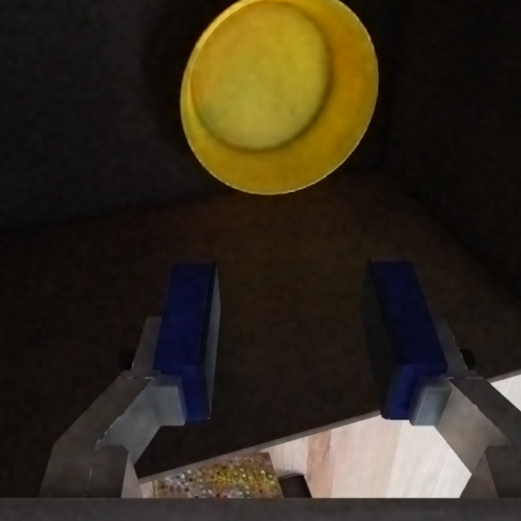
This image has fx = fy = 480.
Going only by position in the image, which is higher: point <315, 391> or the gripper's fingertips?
the gripper's fingertips
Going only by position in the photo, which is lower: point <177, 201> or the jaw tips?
the jaw tips
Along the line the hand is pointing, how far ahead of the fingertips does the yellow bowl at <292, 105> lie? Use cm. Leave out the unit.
21.1
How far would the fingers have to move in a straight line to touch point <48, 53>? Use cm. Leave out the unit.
21.7
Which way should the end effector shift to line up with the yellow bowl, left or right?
right
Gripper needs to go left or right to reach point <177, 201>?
left
